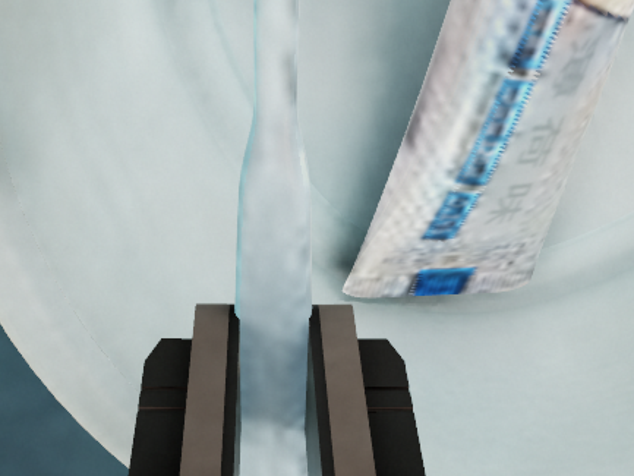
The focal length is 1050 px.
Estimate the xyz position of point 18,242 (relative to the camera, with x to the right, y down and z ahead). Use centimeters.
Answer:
(-5.7, 0.1, 20.0)

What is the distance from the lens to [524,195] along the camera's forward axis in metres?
0.270

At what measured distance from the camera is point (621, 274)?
0.995ft

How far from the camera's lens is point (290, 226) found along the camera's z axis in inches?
5.55

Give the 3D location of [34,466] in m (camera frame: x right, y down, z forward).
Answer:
(-0.091, 0.073, 0.328)

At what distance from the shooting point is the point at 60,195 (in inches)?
8.44

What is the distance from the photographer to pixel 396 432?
0.456 ft

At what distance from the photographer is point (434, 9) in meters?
0.275

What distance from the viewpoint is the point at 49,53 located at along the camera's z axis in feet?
0.703

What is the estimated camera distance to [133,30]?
10.02 inches

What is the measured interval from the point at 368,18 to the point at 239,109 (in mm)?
41

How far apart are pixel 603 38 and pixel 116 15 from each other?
10.9 centimetres

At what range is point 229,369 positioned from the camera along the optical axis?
14.2 centimetres

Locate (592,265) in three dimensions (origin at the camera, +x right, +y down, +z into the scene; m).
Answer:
(0.078, 0.008, 0.306)

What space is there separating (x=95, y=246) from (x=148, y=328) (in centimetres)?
2.2
